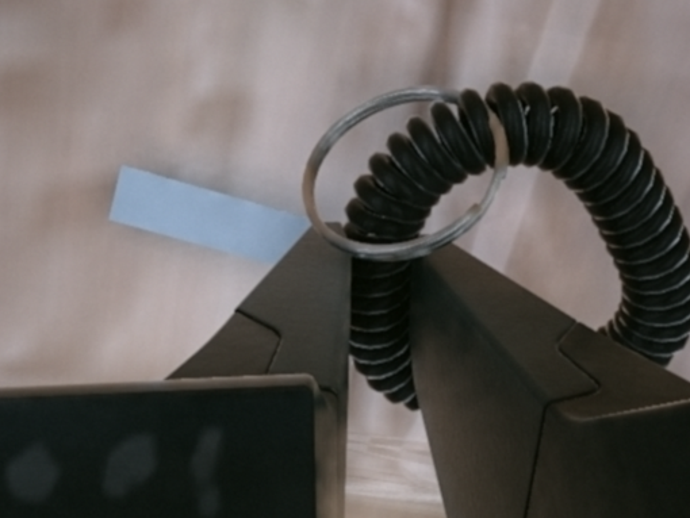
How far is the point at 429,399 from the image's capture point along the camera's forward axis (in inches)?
3.93

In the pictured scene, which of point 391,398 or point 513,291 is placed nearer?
point 513,291

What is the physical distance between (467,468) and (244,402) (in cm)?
5.3

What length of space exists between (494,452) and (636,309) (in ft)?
0.145

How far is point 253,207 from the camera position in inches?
5.25

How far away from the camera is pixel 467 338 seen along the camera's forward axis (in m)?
0.084

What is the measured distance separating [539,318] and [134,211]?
7.5cm

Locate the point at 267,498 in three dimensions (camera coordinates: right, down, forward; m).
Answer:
(-0.004, 0.012, 0.041)

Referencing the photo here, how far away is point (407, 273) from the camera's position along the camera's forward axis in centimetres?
10.7

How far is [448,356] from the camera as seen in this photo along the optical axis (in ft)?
0.298

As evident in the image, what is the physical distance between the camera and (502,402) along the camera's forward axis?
0.244 feet

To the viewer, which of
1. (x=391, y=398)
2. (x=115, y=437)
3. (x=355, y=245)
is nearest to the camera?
(x=115, y=437)

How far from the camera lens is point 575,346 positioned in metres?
0.075

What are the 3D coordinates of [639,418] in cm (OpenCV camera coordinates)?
(1.8, 1.0, 5.0)

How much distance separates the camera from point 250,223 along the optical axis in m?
0.135

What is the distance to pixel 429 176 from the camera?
96mm

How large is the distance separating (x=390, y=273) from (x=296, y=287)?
0.075ft

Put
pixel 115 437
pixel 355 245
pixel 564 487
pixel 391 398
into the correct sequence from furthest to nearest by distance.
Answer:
1. pixel 391 398
2. pixel 355 245
3. pixel 564 487
4. pixel 115 437

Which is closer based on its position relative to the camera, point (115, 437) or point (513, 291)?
point (115, 437)

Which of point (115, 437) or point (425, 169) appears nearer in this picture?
point (115, 437)

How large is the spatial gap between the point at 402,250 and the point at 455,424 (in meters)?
0.020

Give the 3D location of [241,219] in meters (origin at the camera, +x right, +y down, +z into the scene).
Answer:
(-0.017, -0.006, 0.134)
